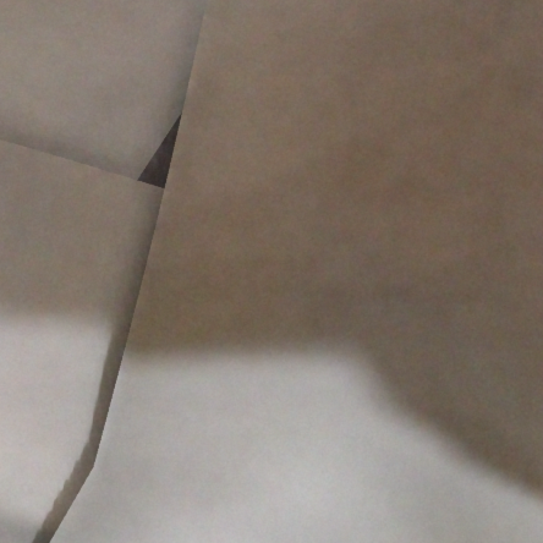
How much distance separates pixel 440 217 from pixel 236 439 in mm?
29

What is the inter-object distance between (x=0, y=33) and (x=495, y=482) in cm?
6.3

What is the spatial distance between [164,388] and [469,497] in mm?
31

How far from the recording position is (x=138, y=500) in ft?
0.251

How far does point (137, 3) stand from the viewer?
0.065 meters

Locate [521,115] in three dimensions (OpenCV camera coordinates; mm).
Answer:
(23, -14, 64)

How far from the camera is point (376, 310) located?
6.9 cm

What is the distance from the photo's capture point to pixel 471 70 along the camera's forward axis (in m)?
0.064

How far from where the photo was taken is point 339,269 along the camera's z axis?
68 mm

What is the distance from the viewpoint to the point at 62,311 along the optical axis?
0.075m

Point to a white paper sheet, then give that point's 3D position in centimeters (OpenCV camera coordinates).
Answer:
(407,190), at (1.2, -0.7, 6.6)

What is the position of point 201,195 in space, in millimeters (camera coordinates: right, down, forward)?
(-6, -7, 67)

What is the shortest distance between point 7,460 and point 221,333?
0.092ft

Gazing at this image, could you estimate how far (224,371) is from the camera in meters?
0.071

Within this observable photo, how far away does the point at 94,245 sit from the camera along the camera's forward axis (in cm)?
7.2
